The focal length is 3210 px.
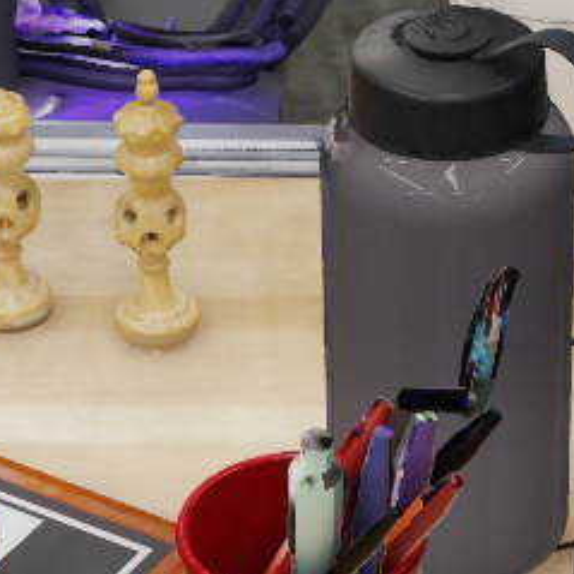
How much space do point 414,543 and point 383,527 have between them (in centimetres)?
3.3

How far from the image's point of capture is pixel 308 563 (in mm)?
1055

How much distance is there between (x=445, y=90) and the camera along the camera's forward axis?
107.4 centimetres

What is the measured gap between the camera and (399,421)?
1.097m

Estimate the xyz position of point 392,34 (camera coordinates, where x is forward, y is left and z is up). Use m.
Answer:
(1.103, -0.036, 0.087)

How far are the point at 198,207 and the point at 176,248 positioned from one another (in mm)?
34

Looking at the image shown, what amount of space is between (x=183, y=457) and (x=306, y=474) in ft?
0.764

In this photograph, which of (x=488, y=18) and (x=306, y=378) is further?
(x=306, y=378)

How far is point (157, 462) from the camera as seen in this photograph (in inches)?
49.40

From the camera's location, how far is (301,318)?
133.5 centimetres

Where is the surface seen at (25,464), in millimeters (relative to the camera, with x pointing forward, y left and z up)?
(1256, 103, -70)

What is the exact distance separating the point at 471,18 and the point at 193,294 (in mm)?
287

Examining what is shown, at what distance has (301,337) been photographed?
52.10 inches

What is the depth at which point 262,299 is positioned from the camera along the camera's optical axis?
4.421 ft

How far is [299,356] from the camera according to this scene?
4.304ft

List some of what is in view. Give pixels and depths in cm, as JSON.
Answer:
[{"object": "light chess queen", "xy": [6, 296], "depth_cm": 132.9}]
